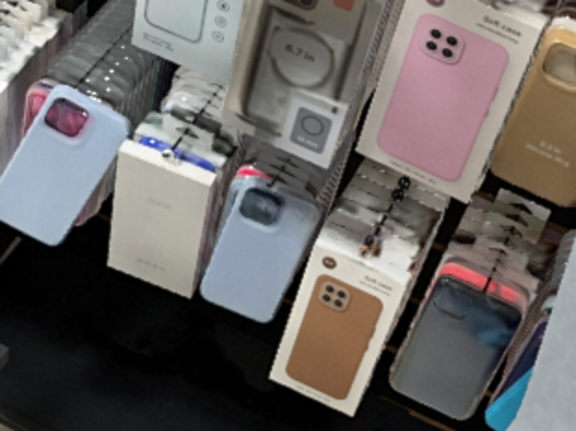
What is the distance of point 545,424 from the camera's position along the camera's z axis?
0.53m

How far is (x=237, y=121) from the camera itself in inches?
42.71

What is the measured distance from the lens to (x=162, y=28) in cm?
109.2

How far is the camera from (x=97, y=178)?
1.25m

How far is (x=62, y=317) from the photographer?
1691 millimetres

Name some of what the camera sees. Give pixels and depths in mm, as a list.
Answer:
- clear ring case (312, 41): 1015 mm
- boxed brown phone case (354, 302): 1188 mm

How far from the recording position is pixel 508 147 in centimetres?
102.7

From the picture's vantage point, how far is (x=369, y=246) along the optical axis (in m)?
1.16

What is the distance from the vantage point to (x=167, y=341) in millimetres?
1698
